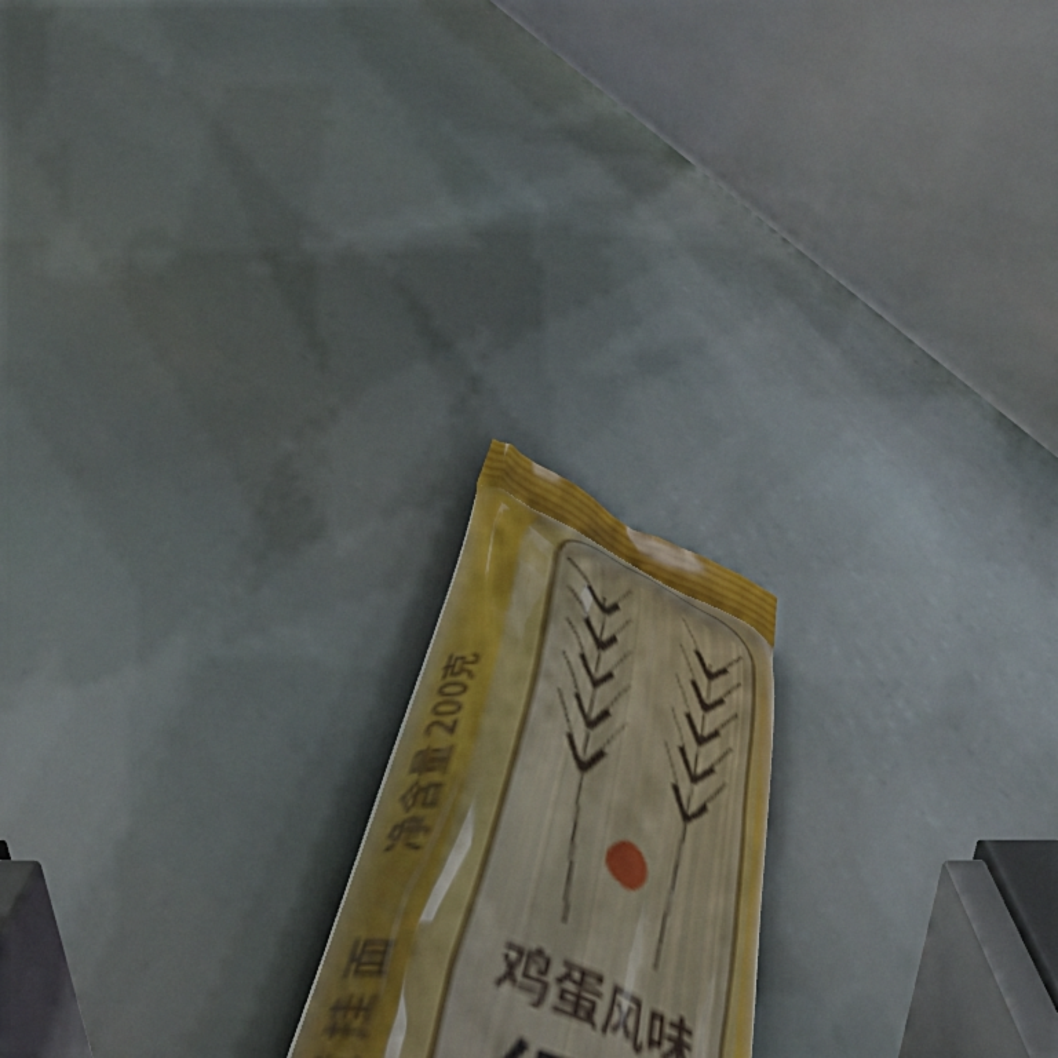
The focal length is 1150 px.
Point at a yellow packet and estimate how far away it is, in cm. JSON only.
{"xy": [554, 759], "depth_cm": 20.7}
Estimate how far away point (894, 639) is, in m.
0.30
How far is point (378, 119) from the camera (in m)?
0.37
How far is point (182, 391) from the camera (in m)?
0.27
